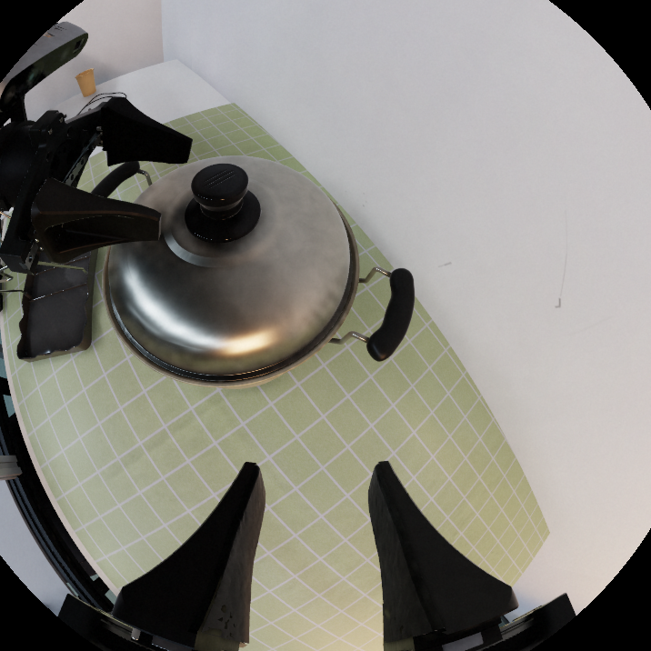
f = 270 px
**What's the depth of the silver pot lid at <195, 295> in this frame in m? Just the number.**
0.150

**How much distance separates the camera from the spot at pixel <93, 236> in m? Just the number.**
0.109

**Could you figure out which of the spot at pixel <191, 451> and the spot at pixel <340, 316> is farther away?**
spot at pixel <191, 451>

